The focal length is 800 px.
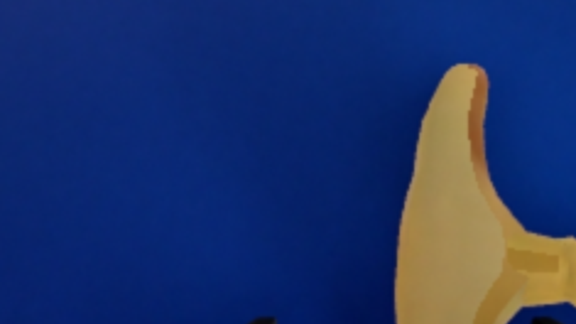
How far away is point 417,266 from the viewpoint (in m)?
0.12

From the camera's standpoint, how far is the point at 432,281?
4.74 inches

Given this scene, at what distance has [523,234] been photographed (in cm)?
12.5

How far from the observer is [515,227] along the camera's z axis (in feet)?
0.41

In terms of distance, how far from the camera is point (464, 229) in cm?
12.5

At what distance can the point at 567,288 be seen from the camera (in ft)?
0.40

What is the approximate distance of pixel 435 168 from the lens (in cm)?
13.2

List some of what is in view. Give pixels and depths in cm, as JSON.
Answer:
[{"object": "yellow t-shaped corkscrew", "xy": [437, 271], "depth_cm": 12.1}]

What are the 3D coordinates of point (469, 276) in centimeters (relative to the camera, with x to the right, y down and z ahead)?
(2.8, 1.8, 12.0)

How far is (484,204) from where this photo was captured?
12.7cm
